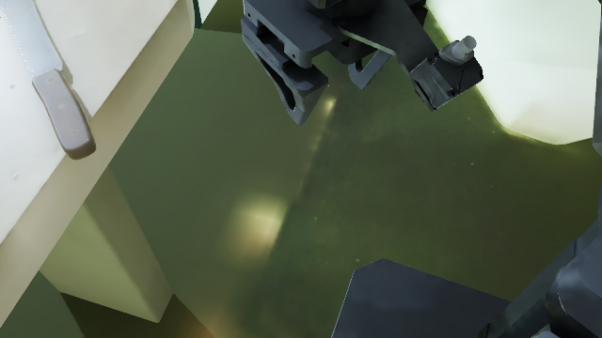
> Camera distance of the knife at x=67, y=130?
491 millimetres
> For this image, determine the depth of pixel x=403, y=271.
1341 millimetres
> Give me the depth of pixel x=444, y=323.
1266 millimetres
> What's the length of the vector from the knife at x=67, y=130 to pixel x=403, y=271?
1024 millimetres
> Would pixel x=374, y=24 be more than 200 millimetres from the camera in this shot? Return a boolean.
True
